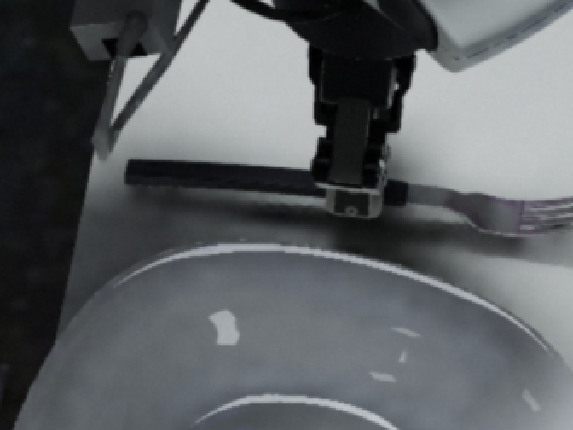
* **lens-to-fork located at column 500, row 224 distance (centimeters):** 160
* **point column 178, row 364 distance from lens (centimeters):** 156
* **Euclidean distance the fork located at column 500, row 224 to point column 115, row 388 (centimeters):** 17
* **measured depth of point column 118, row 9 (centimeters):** 143
